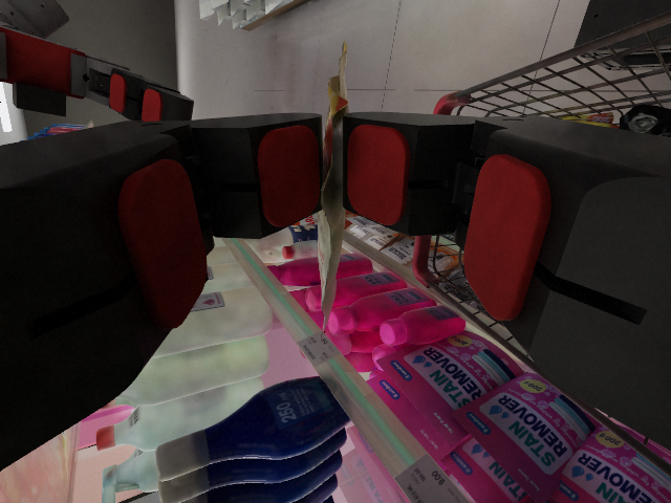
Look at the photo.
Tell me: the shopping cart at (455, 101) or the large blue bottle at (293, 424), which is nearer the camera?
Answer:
The large blue bottle is nearer.
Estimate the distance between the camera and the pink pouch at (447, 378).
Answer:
Maybe 49.8cm.
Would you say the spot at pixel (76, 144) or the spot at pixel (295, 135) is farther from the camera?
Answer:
The farther one is the spot at pixel (295, 135).
